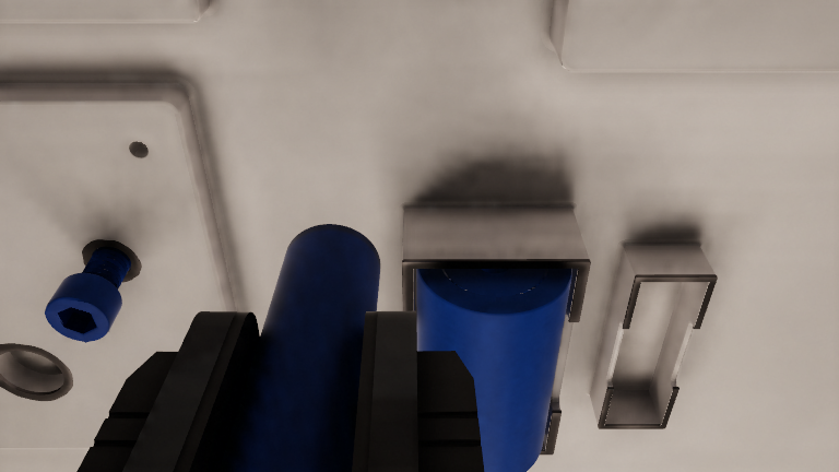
Q1. Give the distance from the end effector fingertips to the small blue fastener located at (79,297). [inches]
A1. 2.8in

